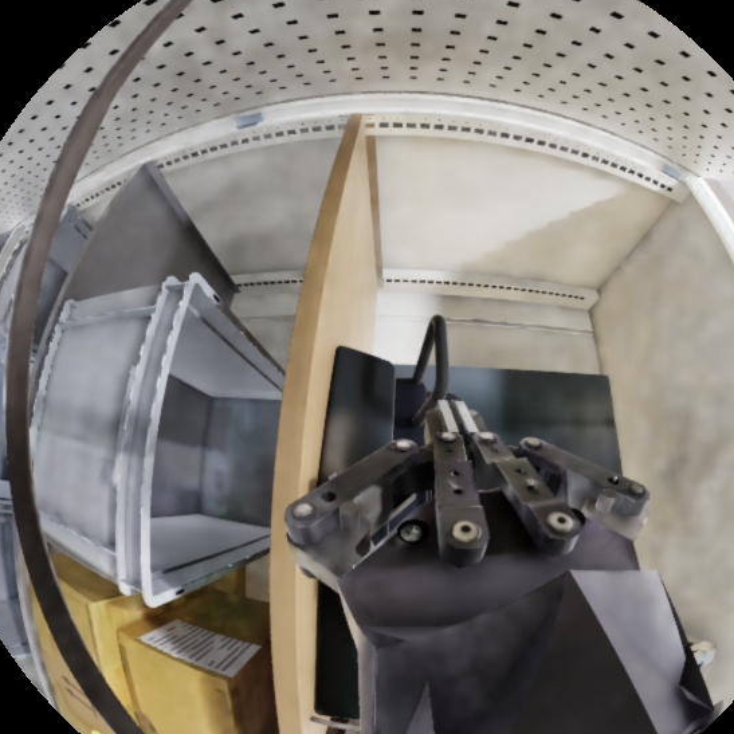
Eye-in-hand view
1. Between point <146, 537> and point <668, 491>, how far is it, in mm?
986 millimeters
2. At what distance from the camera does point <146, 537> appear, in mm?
243 millimeters
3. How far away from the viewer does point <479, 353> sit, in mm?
916 millimeters
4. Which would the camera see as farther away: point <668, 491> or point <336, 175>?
point <668, 491>
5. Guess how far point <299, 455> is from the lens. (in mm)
247 millimeters
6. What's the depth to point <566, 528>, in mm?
59 millimeters
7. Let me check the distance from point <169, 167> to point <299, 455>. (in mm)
720 millimeters
